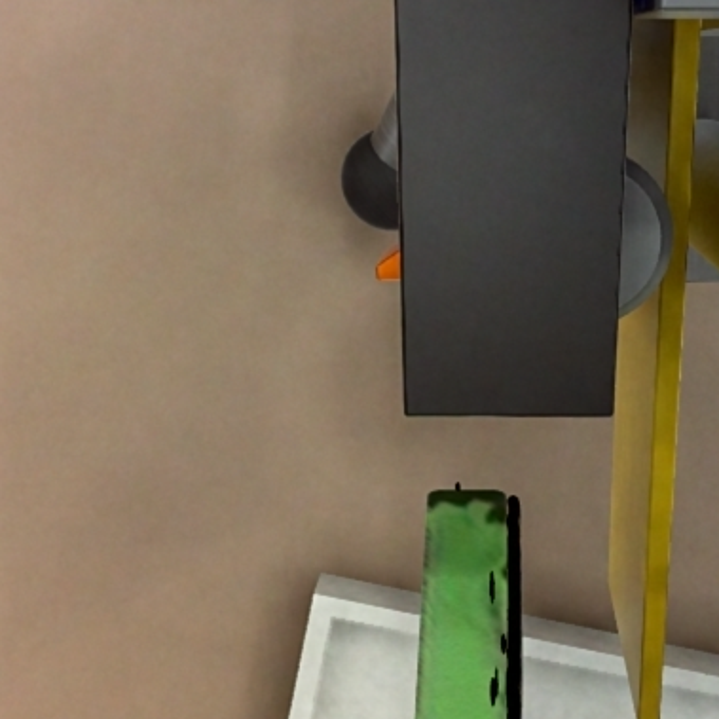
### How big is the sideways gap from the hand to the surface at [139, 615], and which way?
Left: 100 millimetres.

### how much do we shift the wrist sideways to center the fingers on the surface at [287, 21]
Left: 55 millimetres.

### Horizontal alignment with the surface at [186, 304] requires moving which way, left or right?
Left.

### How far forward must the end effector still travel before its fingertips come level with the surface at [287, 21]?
165 millimetres.

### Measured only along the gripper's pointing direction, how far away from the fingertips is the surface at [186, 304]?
145 millimetres.

